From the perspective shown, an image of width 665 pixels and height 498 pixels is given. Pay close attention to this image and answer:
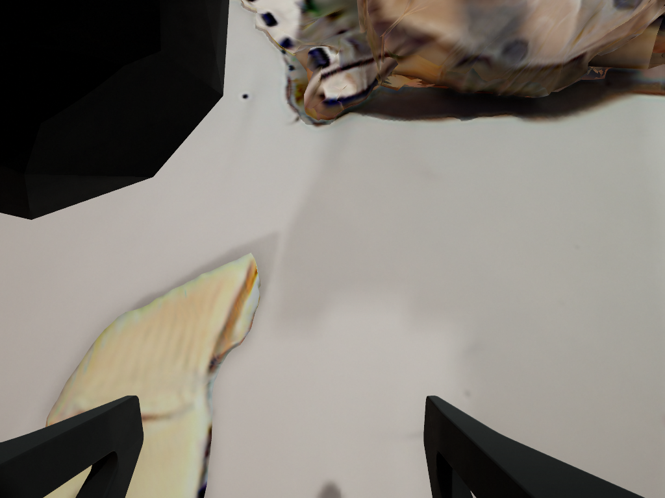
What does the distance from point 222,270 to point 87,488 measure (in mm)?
90

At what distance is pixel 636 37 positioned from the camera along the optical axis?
234 millimetres

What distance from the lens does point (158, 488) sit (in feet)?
0.53

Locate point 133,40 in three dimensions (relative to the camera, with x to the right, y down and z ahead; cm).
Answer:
(-0.7, -0.7, 1.6)

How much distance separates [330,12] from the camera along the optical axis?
0.25 m

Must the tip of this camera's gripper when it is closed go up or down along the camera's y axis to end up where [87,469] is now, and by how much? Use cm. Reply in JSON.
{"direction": "down", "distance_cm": 3.0}

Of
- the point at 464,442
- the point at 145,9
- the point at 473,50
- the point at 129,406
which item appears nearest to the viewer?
the point at 145,9

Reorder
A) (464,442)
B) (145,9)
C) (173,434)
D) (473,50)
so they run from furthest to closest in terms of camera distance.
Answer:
1. (473,50)
2. (173,434)
3. (464,442)
4. (145,9)

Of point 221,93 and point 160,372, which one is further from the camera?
point 160,372

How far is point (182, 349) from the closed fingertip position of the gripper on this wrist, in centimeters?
6.8

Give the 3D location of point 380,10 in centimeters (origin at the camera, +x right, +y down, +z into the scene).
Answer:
(2.0, -10.3, 20.6)

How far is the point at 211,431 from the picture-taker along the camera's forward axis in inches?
6.84

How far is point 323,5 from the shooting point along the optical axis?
0.27 meters

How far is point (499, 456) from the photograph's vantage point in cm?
7.9

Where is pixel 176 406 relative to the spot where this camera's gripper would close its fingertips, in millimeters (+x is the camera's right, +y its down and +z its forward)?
(-43, 12, 46)

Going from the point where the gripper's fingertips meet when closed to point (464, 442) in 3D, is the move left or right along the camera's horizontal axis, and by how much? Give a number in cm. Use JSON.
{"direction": "right", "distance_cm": 3.8}

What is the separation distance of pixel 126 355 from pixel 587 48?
23.5 centimetres

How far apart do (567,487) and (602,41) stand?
217 mm

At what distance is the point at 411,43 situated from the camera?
21.4 cm

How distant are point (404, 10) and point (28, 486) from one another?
0.20 metres

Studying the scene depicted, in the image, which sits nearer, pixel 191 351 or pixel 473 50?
pixel 191 351

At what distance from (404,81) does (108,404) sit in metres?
0.20

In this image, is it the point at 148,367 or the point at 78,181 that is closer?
the point at 78,181

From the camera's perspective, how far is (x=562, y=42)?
0.21m

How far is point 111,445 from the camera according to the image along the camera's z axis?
0.356ft

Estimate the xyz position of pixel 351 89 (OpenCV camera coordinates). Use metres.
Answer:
(0.009, -0.076, 0.227)

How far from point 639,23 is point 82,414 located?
0.27 m
